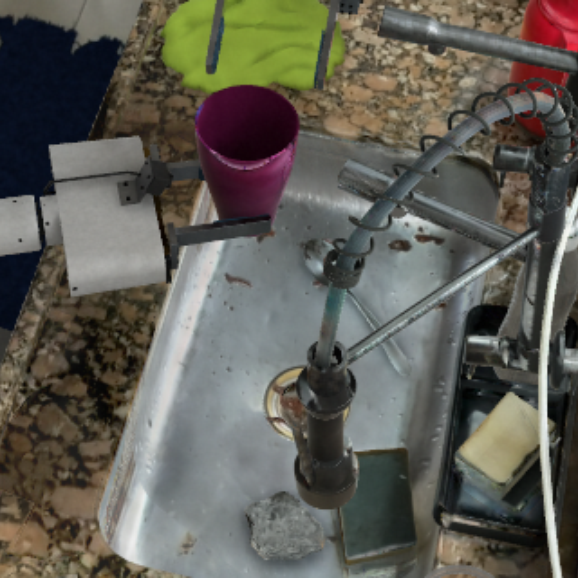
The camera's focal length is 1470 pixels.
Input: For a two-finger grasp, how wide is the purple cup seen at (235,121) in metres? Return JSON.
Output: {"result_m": 0.09}
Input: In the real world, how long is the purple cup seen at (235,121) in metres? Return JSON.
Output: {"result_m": 0.12}
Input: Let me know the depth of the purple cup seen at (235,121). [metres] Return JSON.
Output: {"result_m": 1.36}
